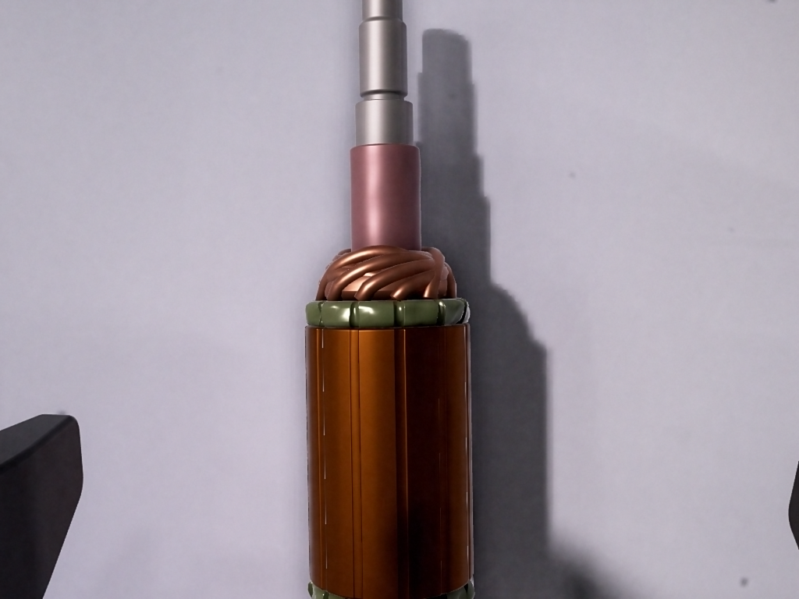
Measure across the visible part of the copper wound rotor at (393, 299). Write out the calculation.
Physical span ≈ 2.9 cm
Endpoints: (311, 300), (464, 299)
Span in pixels = √((464 - 311)² + (300 - 299)²) = 153 px
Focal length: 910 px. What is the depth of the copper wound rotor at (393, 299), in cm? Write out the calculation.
Depth = focal length · physical span / span in pixels = 910 · 2.9 / 153 = 17.2 cm
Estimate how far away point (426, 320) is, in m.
0.163
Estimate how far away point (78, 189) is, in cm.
19.1
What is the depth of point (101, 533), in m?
0.193
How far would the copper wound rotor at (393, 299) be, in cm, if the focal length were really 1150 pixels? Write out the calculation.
Depth = focal length · physical span / span in pixels = 1150 · 2.9 / 153 = 21.8 cm
